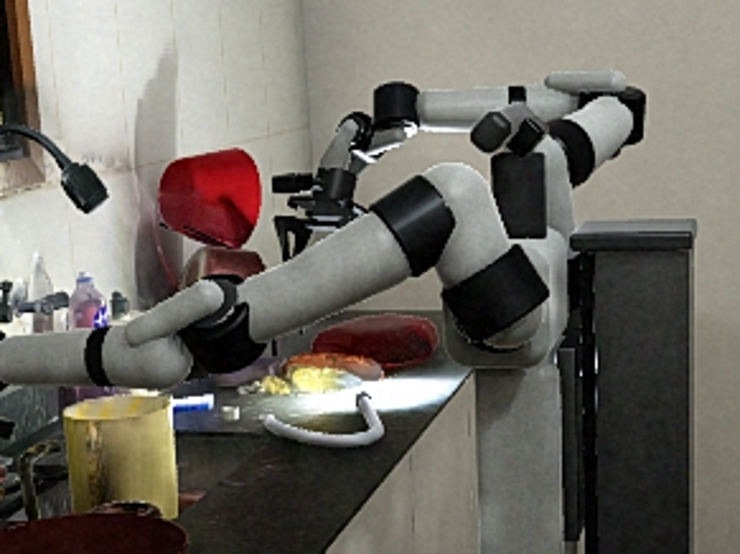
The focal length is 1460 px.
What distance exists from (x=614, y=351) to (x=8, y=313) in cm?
82.7

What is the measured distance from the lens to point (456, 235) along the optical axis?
1.454 meters

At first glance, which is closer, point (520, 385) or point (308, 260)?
point (308, 260)

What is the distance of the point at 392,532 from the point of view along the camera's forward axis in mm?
1996

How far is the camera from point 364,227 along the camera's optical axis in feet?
4.770

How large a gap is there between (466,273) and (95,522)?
46.8cm

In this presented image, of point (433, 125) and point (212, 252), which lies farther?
point (212, 252)

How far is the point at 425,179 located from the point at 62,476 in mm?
668

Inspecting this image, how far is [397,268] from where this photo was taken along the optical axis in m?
1.453

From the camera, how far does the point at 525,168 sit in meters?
1.591

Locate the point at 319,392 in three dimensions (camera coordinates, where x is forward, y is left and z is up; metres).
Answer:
(2.309, 0.081, -0.183)

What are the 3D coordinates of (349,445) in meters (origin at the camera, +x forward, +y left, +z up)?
(1.993, 0.028, -0.231)

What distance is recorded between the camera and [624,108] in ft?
6.230

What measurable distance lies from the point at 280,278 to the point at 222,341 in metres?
0.086

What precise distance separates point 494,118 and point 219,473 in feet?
2.690

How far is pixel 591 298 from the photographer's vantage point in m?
1.581

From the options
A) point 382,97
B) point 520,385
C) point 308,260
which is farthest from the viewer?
point 382,97

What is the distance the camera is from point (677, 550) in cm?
159.4

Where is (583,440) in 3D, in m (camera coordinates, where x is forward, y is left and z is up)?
(1.610, -0.234, -0.180)

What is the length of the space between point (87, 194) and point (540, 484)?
27.83 inches

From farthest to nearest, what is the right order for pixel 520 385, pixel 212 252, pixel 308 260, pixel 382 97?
pixel 212 252, pixel 382 97, pixel 520 385, pixel 308 260

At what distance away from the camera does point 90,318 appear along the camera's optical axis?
2.211 m
